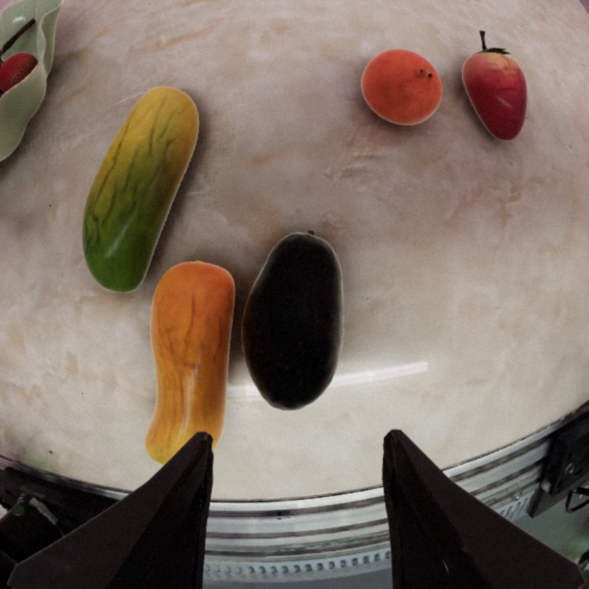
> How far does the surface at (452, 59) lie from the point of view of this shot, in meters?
about 0.154 meters
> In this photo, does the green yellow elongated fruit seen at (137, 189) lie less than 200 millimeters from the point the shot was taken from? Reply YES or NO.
YES
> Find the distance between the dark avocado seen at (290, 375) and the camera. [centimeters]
about 12.5 centimeters
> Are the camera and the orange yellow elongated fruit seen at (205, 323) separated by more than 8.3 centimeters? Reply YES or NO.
YES
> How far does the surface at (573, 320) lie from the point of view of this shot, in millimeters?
about 173 millimeters
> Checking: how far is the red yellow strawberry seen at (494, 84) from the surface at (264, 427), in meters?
about 0.274 meters
